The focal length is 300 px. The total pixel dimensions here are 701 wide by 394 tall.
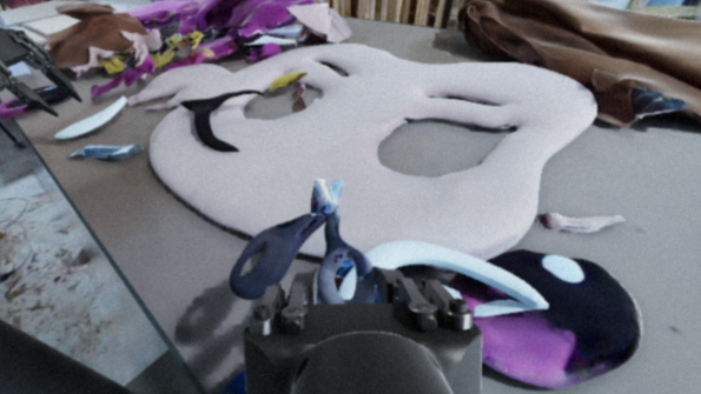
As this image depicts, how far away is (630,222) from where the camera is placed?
42.8 cm

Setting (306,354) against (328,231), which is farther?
(328,231)

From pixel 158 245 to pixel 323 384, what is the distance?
414 millimetres

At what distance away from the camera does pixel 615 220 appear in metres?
0.410

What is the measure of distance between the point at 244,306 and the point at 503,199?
36.2 cm

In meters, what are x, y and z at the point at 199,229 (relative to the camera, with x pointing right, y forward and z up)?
(-0.224, 0.409, -0.049)

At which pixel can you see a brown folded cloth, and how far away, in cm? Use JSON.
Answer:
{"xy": [544, 26], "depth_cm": 79.9}

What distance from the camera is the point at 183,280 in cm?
34.6

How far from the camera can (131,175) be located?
50.4 centimetres

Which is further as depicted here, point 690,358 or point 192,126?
point 192,126

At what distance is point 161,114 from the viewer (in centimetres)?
68.2

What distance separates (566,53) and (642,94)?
0.198m

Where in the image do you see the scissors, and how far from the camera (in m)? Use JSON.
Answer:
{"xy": [277, 253], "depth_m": 0.227}

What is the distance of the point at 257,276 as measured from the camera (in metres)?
0.210

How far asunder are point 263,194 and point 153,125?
0.420 m

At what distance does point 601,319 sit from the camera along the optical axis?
29.7 cm

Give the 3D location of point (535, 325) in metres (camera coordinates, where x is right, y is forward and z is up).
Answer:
(0.171, 0.295, -0.122)

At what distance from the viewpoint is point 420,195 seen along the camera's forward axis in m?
0.430

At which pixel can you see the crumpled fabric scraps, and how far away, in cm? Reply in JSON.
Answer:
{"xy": [126, 60], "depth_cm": 89.9}

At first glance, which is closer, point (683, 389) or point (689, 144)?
point (683, 389)
